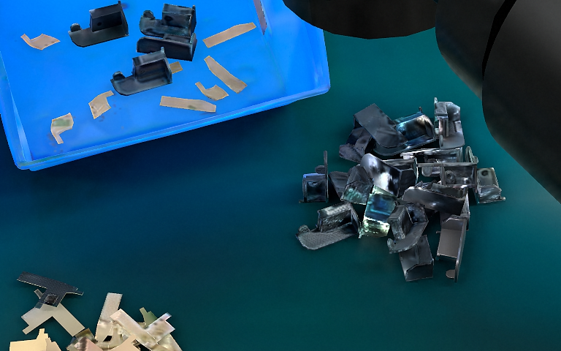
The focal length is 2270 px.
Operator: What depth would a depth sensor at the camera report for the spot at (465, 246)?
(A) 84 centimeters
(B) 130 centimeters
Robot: (A) 84 centimeters
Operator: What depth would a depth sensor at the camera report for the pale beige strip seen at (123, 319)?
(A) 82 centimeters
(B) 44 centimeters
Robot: (A) 82 centimeters
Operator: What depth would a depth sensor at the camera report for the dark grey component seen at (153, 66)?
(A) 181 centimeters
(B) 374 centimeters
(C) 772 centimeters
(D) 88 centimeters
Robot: (D) 88 centimeters
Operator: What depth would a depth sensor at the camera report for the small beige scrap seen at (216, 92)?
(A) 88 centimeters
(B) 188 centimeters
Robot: (A) 88 centimeters
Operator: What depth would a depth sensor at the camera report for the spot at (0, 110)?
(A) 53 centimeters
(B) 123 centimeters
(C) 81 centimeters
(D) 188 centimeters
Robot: (C) 81 centimeters
